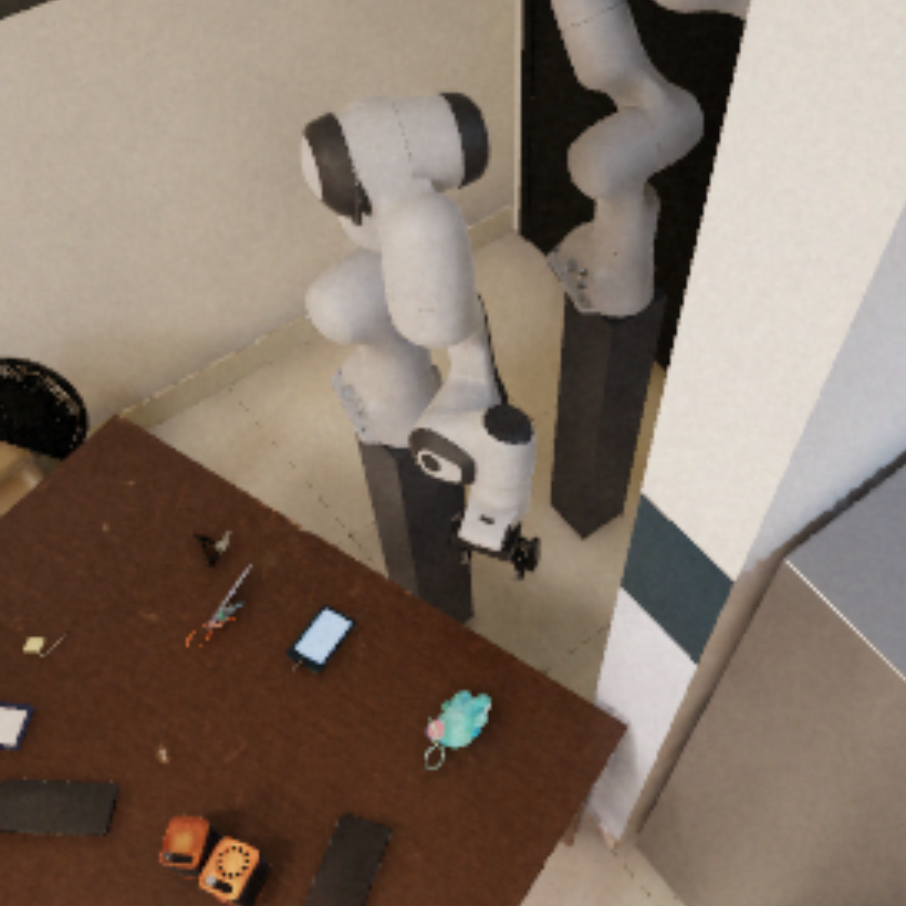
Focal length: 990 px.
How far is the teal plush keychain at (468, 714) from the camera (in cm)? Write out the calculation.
Actual size ≈ 11.1 cm
Edges: (431, 738), (490, 701)
Size in the image = √((490 − 431)² + (738 − 701)²) = 70 px
Depth = focal length × actual size ÷ size in the image = 990 × 11.1 ÷ 70 = 157.0 cm
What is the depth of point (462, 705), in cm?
157.1
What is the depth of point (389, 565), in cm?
226.1
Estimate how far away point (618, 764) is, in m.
1.825
